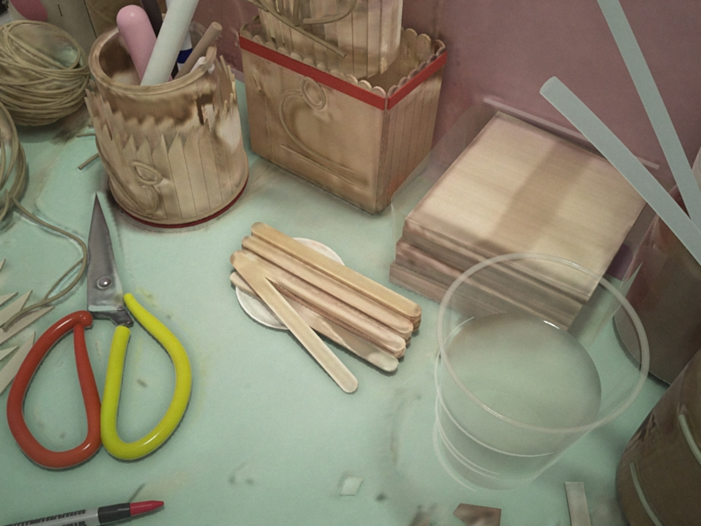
From the lens, the white glue sticks at (620, 23) are about 285 mm away.
Of the point at (410, 323) and the point at (42, 65), the one in front from the camera's view is the point at (410, 323).
Relative to the camera, the craft stick pen holder at (198, 155) sits at a depth of 482 mm.
The picture puts the point at (1, 317) at a depth of 473 mm.
Measured in 3D, the distance from the wooden craft stick at (326, 331) to the white glue sticks at (620, 23) is 251 mm.
